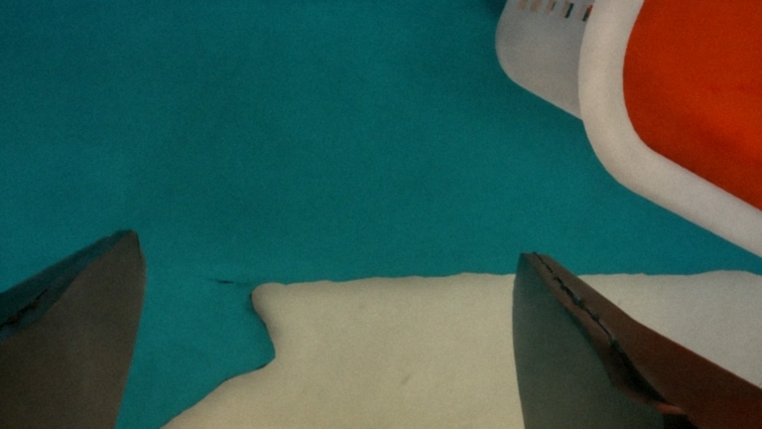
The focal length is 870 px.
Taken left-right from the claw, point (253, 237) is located 49 mm to the left.
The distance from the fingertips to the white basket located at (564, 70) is 166 mm.
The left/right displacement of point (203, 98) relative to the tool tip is 65 mm to the left.
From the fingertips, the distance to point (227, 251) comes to 243 mm.
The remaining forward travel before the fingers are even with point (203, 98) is 169 mm.
